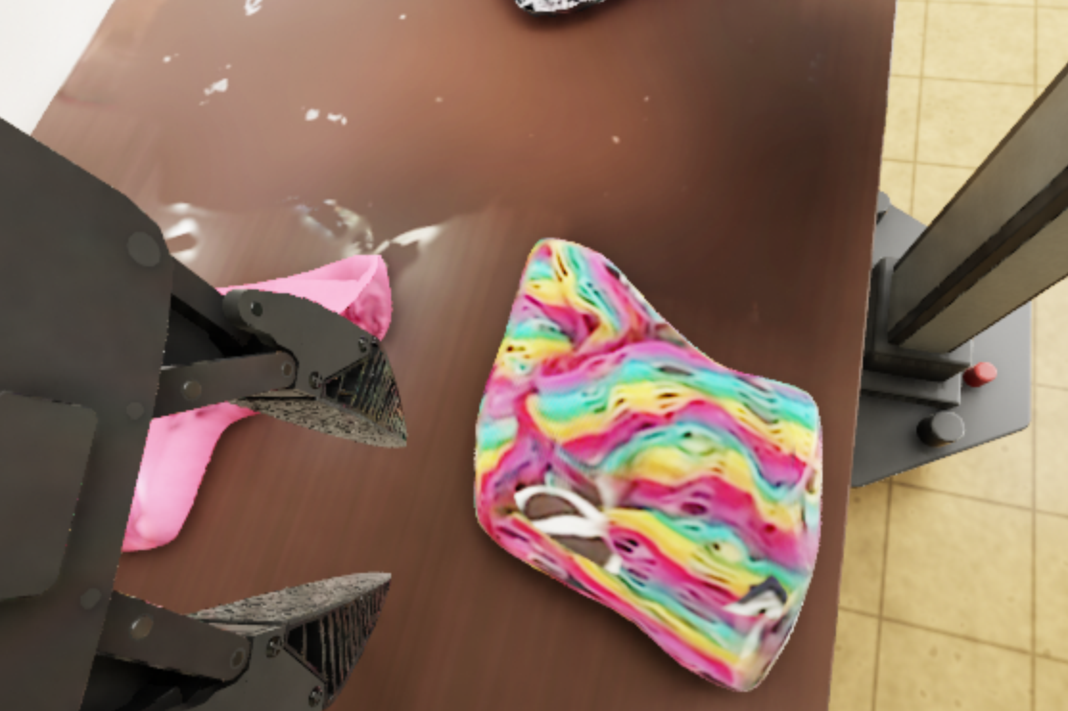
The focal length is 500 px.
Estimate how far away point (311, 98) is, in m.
0.474
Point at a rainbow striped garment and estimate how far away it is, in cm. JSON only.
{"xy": [595, 416], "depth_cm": 29.7}
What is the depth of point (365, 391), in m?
0.149
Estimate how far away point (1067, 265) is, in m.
0.537
